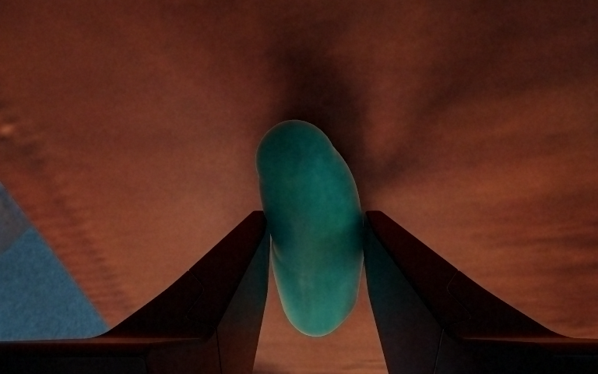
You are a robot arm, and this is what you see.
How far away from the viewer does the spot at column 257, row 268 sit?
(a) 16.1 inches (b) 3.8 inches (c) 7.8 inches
b
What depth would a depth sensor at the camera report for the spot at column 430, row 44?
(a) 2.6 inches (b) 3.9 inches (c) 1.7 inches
b
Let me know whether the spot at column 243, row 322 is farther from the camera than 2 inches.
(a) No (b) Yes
b
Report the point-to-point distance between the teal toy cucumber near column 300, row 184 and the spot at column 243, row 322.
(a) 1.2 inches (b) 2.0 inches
a
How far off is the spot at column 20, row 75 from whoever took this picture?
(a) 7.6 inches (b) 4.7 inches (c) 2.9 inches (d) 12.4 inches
b
